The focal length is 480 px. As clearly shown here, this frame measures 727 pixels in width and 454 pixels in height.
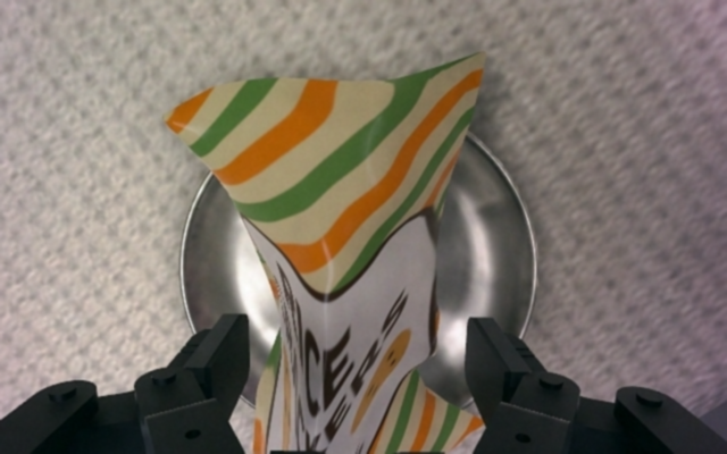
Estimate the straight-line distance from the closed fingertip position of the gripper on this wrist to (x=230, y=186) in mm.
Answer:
64

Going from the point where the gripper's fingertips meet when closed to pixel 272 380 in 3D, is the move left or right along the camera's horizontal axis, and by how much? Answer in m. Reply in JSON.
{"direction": "left", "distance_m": 0.032}

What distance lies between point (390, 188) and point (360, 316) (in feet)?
0.123

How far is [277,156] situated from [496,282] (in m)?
0.107

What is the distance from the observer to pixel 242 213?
0.510ft

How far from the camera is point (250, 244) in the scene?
197 millimetres

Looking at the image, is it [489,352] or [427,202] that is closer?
[489,352]

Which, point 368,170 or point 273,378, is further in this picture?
point 273,378

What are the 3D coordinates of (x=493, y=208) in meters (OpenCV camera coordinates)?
(0.051, -0.007, 0.189)

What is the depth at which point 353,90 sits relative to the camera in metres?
0.144

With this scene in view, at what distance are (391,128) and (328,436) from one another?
0.089 m

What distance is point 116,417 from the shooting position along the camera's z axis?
99 millimetres

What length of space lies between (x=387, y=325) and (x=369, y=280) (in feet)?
0.059

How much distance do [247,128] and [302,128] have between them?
2.1cm

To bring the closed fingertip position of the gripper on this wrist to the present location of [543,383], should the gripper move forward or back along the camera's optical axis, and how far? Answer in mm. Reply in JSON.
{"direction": "back", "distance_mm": 47}

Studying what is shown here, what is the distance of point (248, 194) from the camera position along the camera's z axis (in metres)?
0.147

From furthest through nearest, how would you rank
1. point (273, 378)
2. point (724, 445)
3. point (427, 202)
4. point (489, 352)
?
point (273, 378), point (427, 202), point (489, 352), point (724, 445)

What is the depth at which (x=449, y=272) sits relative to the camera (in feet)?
0.651

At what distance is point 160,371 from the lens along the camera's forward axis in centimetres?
10.5

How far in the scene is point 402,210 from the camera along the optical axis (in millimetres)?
142

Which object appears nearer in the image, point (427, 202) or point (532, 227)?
point (427, 202)

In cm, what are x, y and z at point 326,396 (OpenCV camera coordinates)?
(-1.0, 4.6, 13.0)

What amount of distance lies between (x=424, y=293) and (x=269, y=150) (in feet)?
0.226

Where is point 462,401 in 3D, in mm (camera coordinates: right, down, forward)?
(41, 71, 196)

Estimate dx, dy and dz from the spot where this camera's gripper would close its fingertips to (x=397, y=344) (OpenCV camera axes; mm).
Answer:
(13, 1, 3)

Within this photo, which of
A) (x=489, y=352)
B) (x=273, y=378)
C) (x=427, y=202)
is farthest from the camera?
(x=273, y=378)

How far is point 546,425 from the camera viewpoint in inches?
3.23
